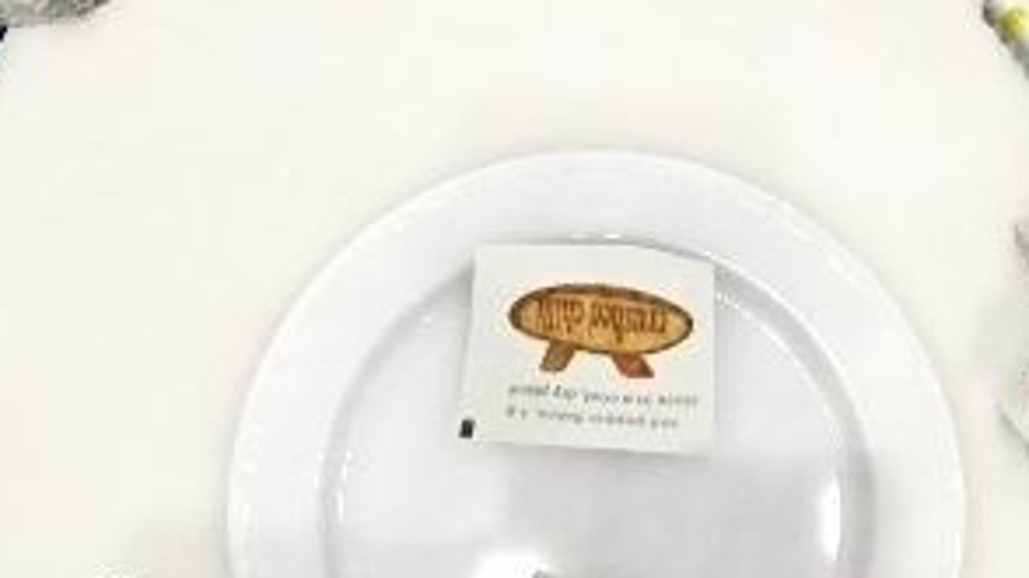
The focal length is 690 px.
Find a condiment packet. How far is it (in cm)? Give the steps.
Pixel: (642, 380)
Edges: (469, 338), (713, 353)
Apparent size = √((713 - 469)² + (353 - 338)²) = 244 px
Actual size ≈ 6.1 cm
Depth = focal length · actual size / apparent size = 690 · 6.1 / 244 = 17.2 cm
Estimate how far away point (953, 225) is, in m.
0.192
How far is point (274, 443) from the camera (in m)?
0.162
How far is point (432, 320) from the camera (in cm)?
17.8
